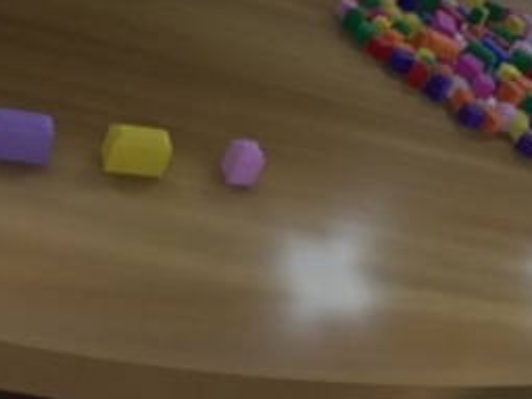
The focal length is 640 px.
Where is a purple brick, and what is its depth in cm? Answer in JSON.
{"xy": [36, 141], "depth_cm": 15.6}
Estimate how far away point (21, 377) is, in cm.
12.7
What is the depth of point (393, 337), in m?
0.156
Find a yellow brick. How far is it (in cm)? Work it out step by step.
Location: (153, 153)
Edge pixels: (102, 146), (170, 154)
Span in the image = √((170 - 102)² + (154 - 146)²) = 68 px
Physical span ≈ 1.8 cm
Depth = focal length × physical span / span in the image = 640 × 1.8 / 68 = 16.9 cm
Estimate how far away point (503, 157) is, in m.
0.260
